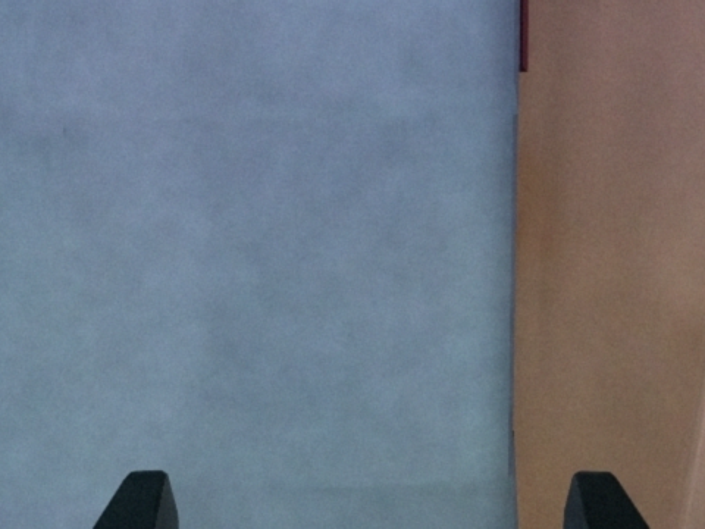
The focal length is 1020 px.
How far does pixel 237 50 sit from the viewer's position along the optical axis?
16.0cm

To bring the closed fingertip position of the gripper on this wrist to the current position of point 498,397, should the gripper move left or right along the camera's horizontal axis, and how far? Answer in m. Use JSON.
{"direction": "right", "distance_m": 0.025}

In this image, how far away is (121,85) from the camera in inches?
6.34

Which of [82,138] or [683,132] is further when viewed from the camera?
[683,132]

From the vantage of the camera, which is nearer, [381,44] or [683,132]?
[381,44]

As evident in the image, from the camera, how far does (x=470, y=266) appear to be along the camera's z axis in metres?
0.177

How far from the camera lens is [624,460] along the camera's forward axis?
0.287 meters

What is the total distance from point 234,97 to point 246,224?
2.2cm

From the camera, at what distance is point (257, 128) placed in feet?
0.542

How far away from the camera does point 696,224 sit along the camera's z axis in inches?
10.68

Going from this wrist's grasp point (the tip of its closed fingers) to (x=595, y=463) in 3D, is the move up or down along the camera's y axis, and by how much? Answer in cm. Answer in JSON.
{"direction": "down", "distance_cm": 3.1}

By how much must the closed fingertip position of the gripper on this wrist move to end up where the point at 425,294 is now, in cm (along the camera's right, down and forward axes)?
(1.1, -2.0, 6.8)

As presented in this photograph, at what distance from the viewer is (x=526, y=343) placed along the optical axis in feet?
0.918

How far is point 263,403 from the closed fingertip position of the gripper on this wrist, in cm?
8.0

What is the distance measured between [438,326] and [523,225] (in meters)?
0.098

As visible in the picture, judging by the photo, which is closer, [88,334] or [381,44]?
[381,44]

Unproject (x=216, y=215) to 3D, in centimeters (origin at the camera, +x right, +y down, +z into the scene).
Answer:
(-2.3, -0.8, 17.2)

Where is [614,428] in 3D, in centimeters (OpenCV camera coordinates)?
(7.4, 4.6, 28.5)

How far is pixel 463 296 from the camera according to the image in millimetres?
179

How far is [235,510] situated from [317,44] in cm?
9.2

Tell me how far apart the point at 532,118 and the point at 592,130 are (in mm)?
16

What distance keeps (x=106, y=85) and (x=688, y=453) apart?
0.660 feet

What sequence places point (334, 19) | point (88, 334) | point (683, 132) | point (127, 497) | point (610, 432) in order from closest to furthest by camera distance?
point (127, 497) < point (334, 19) < point (88, 334) < point (683, 132) < point (610, 432)

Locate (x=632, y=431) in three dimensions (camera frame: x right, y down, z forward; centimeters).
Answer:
(7.9, 4.7, 28.5)

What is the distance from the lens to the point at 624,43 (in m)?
0.260

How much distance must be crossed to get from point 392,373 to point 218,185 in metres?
0.047

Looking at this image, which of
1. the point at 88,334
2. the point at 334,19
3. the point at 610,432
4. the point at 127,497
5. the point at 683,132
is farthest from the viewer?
the point at 610,432
